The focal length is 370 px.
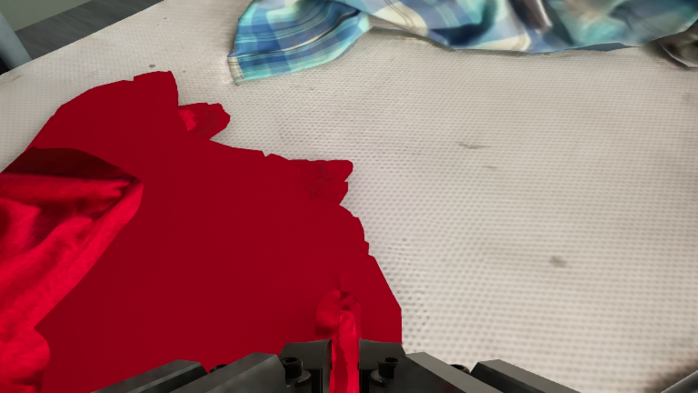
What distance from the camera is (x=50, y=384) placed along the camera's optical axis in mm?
144

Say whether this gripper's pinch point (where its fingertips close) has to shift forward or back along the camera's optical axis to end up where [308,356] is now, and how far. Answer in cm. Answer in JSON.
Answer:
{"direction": "back", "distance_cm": 4.9}

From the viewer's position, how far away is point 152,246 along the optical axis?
0.582 feet

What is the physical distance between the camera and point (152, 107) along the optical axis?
0.249 metres

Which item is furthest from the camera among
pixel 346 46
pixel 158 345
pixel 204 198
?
pixel 346 46

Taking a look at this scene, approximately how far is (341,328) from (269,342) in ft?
0.107

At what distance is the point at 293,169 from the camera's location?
203 mm

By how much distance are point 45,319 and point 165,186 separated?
7.8cm

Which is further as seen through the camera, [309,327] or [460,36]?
[460,36]

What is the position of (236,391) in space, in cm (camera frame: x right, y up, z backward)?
(-1.7, -3.0, -5.7)

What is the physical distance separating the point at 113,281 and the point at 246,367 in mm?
138

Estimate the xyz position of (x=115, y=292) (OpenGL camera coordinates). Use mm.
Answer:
(-103, -42, -163)

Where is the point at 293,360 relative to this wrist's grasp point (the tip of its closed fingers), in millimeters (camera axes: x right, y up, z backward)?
(-10, 22, 65)

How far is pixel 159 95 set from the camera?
257mm

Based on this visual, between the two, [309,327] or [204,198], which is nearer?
[309,327]

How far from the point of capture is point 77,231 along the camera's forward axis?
183 mm

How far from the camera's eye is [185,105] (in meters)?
0.264

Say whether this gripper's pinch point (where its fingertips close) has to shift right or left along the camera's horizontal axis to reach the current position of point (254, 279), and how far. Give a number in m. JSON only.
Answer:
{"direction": "left", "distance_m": 0.040}

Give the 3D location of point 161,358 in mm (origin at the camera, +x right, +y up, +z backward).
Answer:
(-73, -63, -144)

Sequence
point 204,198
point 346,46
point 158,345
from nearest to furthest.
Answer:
point 158,345 < point 204,198 < point 346,46

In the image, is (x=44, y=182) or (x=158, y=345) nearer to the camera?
(x=158, y=345)

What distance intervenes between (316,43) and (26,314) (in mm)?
260

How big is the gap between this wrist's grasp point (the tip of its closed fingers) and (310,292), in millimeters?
26

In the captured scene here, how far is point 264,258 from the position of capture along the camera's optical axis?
16.9 centimetres

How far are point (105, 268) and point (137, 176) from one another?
0.193 feet

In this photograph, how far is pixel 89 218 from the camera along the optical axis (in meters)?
0.188

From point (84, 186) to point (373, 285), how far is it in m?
0.167
